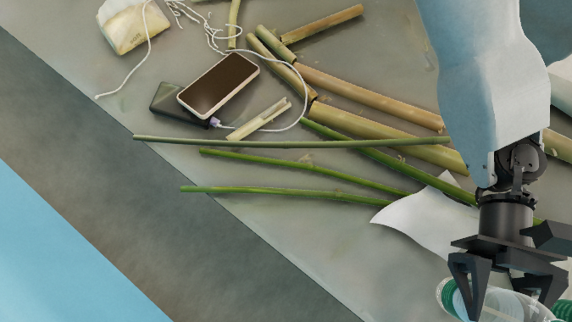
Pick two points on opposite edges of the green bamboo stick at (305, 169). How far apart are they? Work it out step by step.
True size ≈ 39.4 cm
Endpoints: (202, 147), (404, 190)
Apparent size = √((404 − 202)² + (190 − 147)²) = 207 px
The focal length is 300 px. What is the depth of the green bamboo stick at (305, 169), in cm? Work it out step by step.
Depth = focal length × true size ÷ apparent size = 300 × 39.4 ÷ 207 = 57.1 cm
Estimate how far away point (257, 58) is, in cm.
64.9
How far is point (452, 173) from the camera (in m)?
0.57
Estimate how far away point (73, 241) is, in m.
1.28
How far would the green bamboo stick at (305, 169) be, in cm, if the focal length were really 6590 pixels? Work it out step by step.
Depth = focal length × true size ÷ apparent size = 6590 × 39.4 ÷ 207 = 1254.3 cm
